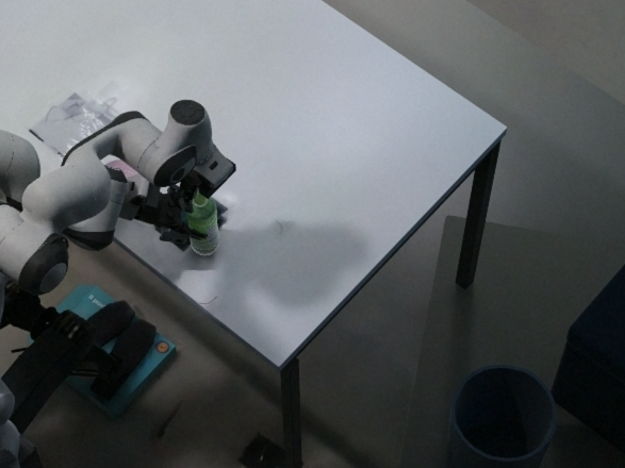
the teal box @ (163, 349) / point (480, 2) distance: 5.0 ft.
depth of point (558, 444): 14.1 ft.
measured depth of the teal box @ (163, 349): 14.4 ft.
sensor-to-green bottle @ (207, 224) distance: 11.8 ft.
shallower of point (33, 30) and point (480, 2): Point (33, 30).
